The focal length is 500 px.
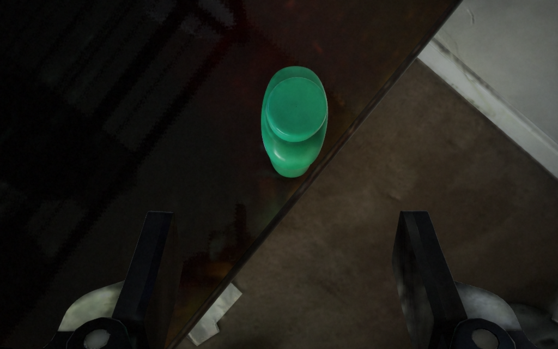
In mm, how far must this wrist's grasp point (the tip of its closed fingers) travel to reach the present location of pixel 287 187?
125

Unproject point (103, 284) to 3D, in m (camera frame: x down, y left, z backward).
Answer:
(0.060, 0.095, -0.269)

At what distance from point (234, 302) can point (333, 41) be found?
85.4 cm

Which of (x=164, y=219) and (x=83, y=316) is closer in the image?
(x=83, y=316)

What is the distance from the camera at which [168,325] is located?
0.128 metres

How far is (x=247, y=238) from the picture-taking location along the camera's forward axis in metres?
0.270

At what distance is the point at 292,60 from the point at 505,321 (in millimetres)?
196

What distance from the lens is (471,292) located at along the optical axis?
0.115 m

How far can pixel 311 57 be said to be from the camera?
27.5 centimetres

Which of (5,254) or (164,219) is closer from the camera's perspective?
(164,219)

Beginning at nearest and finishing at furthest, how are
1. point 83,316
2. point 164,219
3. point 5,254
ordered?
point 83,316 < point 164,219 < point 5,254

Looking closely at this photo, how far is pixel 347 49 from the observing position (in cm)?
27.5

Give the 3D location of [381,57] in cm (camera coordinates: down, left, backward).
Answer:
(-6.5, -5.7, -27.5)

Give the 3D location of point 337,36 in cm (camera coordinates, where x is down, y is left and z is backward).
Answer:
(-7.6, -3.2, -27.5)

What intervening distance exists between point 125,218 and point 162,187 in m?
0.026

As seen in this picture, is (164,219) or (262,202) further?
(262,202)

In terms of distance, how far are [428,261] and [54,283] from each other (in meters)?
0.221

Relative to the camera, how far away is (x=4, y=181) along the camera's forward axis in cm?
27.2

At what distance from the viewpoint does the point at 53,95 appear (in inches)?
10.78

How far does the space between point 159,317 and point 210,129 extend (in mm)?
166

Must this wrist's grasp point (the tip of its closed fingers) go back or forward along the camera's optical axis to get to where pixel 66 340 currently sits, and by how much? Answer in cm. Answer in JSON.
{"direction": "back", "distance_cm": 4.2}

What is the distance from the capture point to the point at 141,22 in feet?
0.905

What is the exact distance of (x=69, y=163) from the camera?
0.892ft

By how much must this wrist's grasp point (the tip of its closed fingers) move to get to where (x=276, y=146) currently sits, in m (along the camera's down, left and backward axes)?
(-0.025, 0.003, -0.043)

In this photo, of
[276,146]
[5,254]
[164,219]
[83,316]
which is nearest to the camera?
[83,316]

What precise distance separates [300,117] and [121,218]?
5.60 inches

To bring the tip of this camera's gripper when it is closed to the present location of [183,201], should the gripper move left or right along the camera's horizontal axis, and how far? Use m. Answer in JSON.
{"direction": "left", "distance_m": 0.055}
